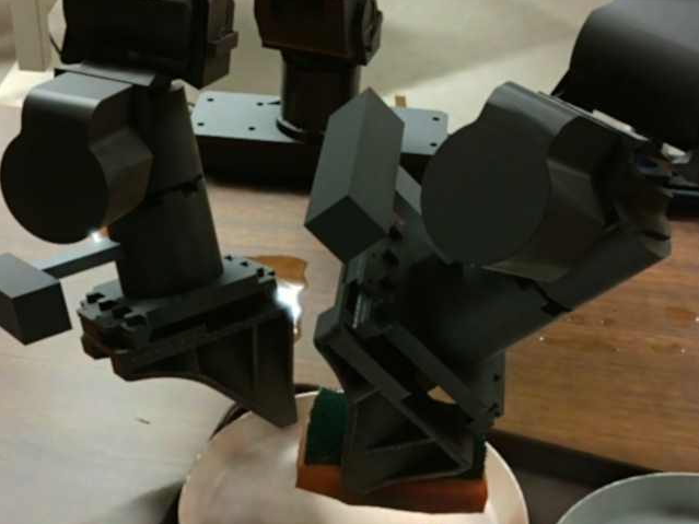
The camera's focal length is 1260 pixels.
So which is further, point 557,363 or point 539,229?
point 557,363

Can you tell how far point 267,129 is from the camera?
approximately 97 cm

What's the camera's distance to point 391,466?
approximately 62 cm

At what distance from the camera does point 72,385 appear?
approximately 77 cm

